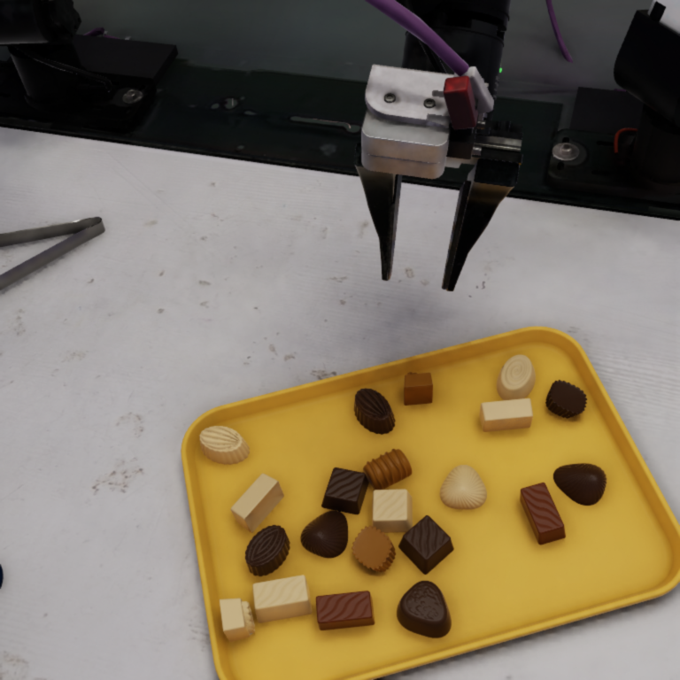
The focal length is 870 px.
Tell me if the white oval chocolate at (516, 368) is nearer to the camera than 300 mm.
nope

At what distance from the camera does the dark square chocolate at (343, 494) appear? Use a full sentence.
Along the camera's viewing axis, the dark square chocolate at (343, 494) is 594 mm out.

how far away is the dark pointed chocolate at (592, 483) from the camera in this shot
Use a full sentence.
The camera's distance to the dark pointed chocolate at (592, 483) comes out to 584 mm.

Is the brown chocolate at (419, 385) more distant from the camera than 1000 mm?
nope

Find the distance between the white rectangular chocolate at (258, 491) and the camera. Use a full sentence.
From where the picture was taken, the white rectangular chocolate at (258, 491) is about 595 mm away.

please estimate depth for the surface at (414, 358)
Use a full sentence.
From the lens, the surface at (414, 358) is about 662 mm away.

